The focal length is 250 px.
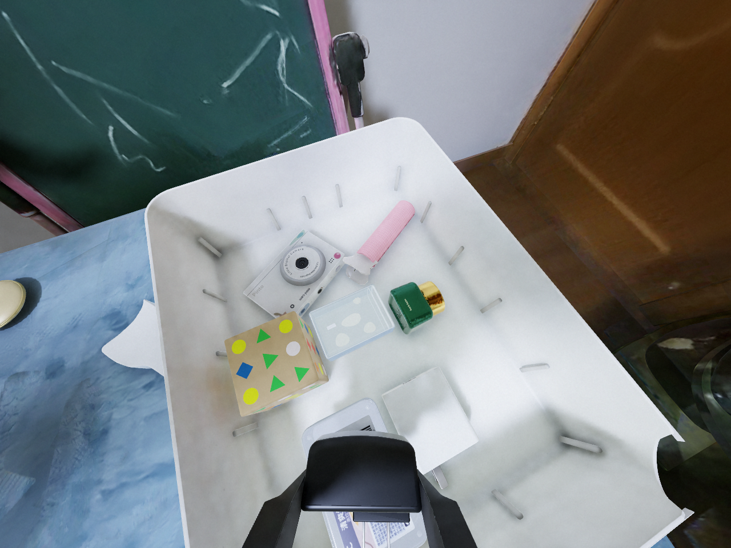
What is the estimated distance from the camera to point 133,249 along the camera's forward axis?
28.6 centimetres

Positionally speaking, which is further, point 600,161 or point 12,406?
point 600,161

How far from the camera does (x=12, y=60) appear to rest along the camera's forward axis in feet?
0.987

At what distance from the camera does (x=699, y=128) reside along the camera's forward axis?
0.689 m

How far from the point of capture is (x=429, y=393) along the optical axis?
196 mm

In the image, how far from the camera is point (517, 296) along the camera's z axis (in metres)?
0.201

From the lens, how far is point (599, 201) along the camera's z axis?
98.1 cm

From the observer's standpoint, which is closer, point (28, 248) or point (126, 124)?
point (28, 248)

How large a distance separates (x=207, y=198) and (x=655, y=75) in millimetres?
1220

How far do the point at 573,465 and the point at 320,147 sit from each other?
324mm

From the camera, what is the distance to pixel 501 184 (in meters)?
1.215

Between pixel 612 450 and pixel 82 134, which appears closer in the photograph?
pixel 612 450

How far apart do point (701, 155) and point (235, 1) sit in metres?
1.176

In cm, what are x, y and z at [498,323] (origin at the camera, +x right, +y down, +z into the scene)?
(12.5, 4.7, 23.6)

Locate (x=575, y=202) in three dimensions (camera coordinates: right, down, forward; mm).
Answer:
(893, -305, 1066)

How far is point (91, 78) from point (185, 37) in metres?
0.135

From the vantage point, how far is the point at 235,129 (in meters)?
0.423
